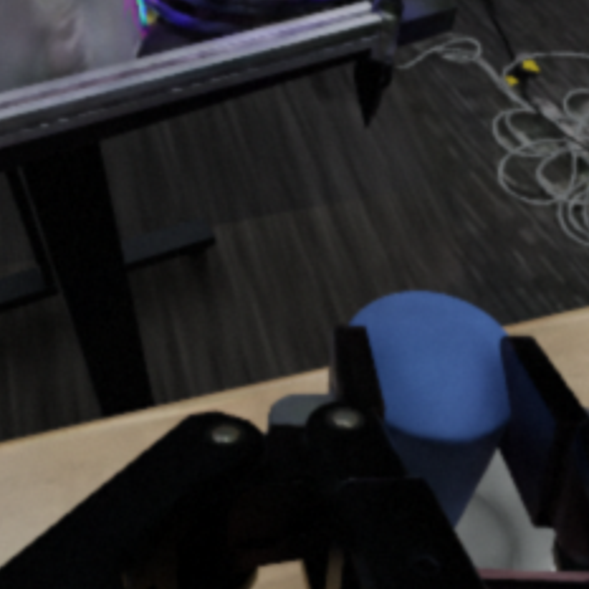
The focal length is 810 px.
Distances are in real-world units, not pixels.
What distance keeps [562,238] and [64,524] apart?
5.781 feet

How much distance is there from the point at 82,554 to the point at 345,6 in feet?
1.96

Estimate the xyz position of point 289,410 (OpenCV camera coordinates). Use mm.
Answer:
(-1, 20, 136)

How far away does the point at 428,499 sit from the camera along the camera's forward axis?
0.321 feet

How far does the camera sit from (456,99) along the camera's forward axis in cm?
198.5

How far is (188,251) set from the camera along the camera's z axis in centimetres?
159.8

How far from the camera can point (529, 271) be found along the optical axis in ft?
5.55

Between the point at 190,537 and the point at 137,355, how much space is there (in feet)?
3.20

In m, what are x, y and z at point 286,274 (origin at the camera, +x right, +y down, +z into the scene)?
(-0.015, -0.041, 1.668)

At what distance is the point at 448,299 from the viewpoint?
0.576 ft

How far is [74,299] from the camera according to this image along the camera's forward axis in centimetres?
92.5

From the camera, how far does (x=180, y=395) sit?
4.928 feet

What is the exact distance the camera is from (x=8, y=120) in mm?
546

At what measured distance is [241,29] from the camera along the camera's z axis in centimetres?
62.6

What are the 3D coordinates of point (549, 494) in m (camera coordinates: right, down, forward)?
(0.043, 0.034, 0.138)
